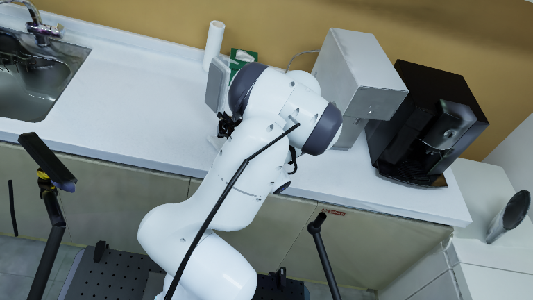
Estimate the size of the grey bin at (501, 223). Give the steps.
Real size: about 27.6 cm
Edge pixels: (487, 243), (530, 194)
Size in pixels = sqrt((530 - 487)^2 + (243 - 194)^2) = 65 px
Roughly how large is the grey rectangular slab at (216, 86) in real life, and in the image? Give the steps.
Real size: about 17.3 cm
Edge pixels: (213, 110), (221, 61)
Size in pixels = sqrt((221 - 213)^2 + (110 - 61)^2) = 50 px
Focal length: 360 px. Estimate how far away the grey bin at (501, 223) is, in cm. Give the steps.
Distance from the camera = focal length * real size / size in pixels = 360 * 27.6 / 65 = 152.9 cm
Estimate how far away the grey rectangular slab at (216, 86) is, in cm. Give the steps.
Distance from the camera = focal length * real size / size in pixels = 360 * 17.3 / 50 = 124.6 cm
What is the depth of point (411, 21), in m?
1.46
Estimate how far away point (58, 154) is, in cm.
122.1
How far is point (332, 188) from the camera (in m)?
1.30
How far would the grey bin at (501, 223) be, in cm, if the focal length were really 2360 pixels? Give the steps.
Distance from the camera = focal length * real size / size in pixels = 2360 * 27.6 / 65 = 1002.1 cm
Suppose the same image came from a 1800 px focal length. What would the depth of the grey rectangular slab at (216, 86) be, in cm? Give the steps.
Distance from the camera = focal length * real size / size in pixels = 1800 * 17.3 / 50 = 622.8 cm
